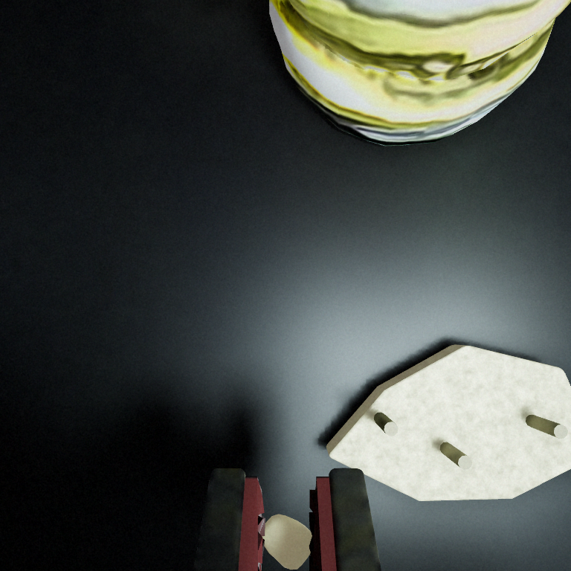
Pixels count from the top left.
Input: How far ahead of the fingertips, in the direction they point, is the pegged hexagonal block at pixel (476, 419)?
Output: 3.9cm
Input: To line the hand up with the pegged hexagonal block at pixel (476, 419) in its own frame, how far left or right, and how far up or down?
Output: Right: 4.5cm, down: 1.6cm
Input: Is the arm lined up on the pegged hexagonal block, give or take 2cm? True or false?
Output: False
